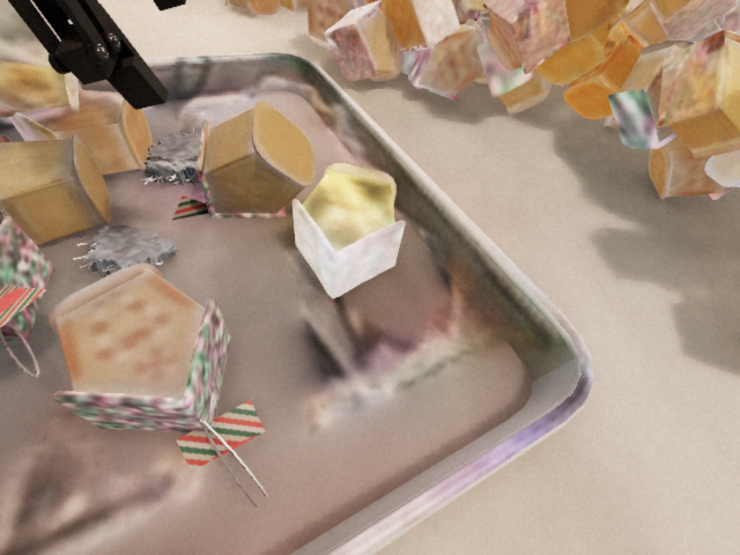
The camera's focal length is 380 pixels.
Q1. how far is the spot at pixel [417, 206] from the house ornament located at [163, 374] in real life
A1. about 198 millimetres

Q2. distance camera the spot at pixel [8, 412]
A2. about 185 millimetres

Q3. From the camera, how far is the house ornament located at [163, 374]?
A3. about 163 millimetres

Q4. Compute the depth of the spot at pixel [37, 312] in camera coordinates.
A4. about 219 millimetres

Q5. I want to know how far the spot at pixel [458, 56] is from the spot at pixel [231, 416].
A5. about 399 millimetres

Q6. How far would I have to move to get from the spot at pixel [579, 384] to the spot at pixel [37, 312] in a straight line?
A6. about 295 millimetres

Q7. Estimate how far from the lens the spot at pixel [579, 384] is.
A7. about 185 millimetres

Q8. what's the real distance the spot at pixel [8, 412] to the spot at pixel [320, 224]
A8. about 180 millimetres

